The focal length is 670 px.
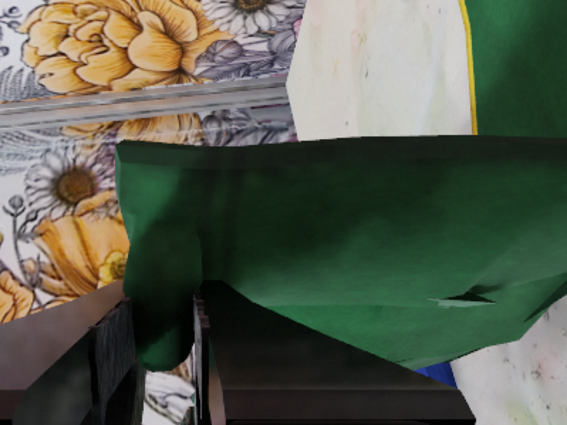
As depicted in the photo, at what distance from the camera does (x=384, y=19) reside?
1.892 ft

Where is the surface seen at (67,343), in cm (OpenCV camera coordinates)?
(-2.5, 1.5, 7.3)

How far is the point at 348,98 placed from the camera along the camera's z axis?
0.690 m

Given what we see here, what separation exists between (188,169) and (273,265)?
0.141 ft

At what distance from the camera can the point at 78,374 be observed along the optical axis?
75mm

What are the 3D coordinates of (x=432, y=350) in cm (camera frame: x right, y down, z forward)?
(6.5, 6.2, 30.6)

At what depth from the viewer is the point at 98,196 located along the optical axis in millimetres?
906

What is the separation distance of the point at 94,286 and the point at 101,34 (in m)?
0.322

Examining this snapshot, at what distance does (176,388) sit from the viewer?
82.1 centimetres

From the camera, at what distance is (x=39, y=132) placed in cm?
93.0

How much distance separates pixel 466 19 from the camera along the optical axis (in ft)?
1.424

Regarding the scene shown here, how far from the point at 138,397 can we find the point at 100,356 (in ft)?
0.122

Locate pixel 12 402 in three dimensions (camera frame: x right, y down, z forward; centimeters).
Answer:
(-2.3, 1.6, 5.4)

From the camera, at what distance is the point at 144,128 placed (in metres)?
0.957

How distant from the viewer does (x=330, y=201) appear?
115mm
